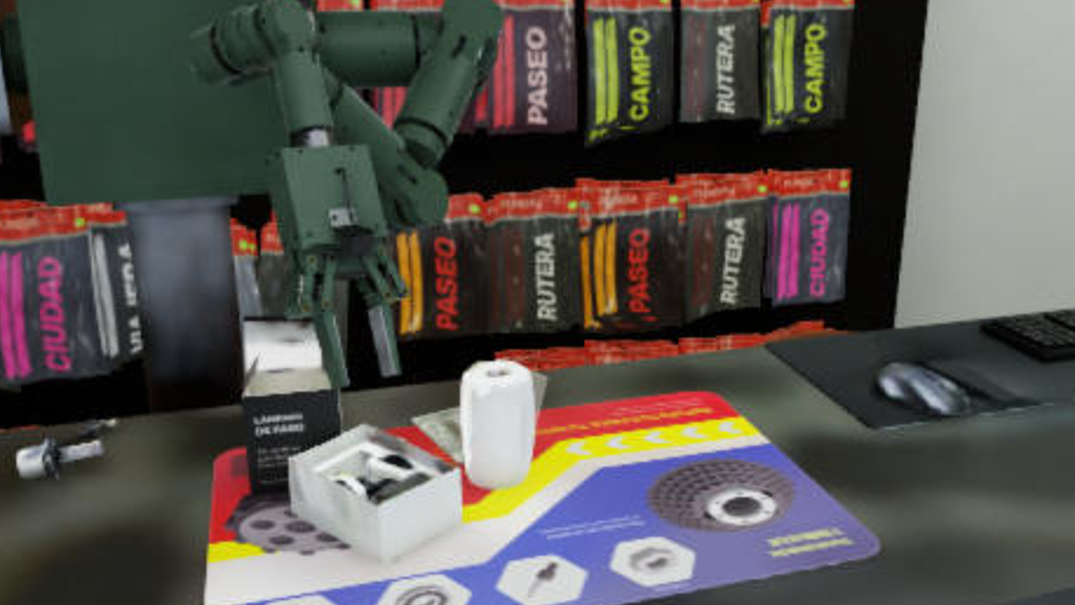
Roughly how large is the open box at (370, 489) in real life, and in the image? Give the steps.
Real span ≈ 16.3 cm
Opposite edges: (300, 453), (446, 529)
Span in pixels = √((446 - 300)² + (529 - 453)²) = 165 px
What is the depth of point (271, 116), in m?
1.29
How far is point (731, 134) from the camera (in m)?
2.73
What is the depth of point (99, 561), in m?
0.89
